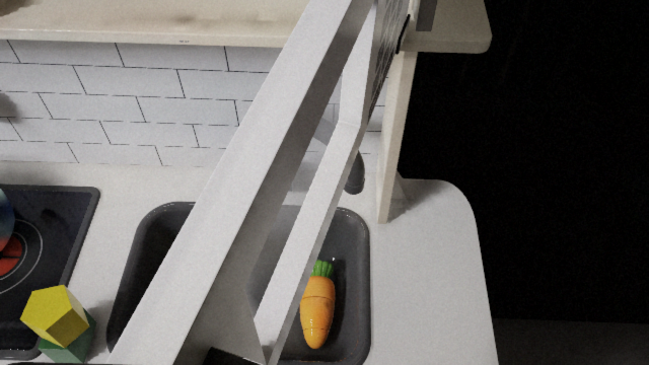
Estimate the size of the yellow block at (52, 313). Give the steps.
Actual size ≈ 5.3 cm
Endpoints: (32, 291), (75, 338)
Size in pixels = sqrt((75 - 32)^2 + (338 - 291)^2) = 64 px
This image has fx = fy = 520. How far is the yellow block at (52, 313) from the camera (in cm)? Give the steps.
Depth = focal length * actual size / size in pixels = 520 * 5.3 / 64 = 43.1 cm
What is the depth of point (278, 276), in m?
0.21
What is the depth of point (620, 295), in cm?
109.4
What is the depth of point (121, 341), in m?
0.09
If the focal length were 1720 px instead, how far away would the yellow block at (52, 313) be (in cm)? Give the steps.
Depth = focal length * actual size / size in pixels = 1720 * 5.3 / 64 = 142.4 cm
